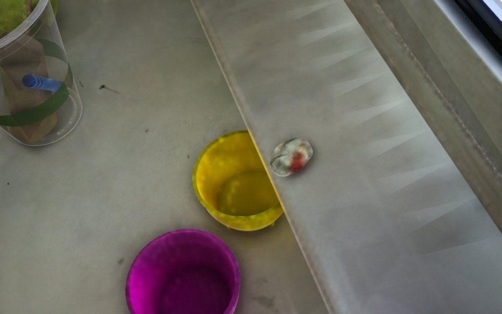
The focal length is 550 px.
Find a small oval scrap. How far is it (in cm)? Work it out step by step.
Location: (287, 155)
Endpoints: (270, 167), (310, 144)
Span in pixels = sqrt((310 - 270)**2 + (167 - 144)**2) = 46 px
Actual span ~ 2.3 cm
Depth = focal length * actual span / span in pixels = 550 * 2.3 / 46 = 27.5 cm
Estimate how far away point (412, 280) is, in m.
0.229
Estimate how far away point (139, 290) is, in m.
0.293
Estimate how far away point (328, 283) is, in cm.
23.2
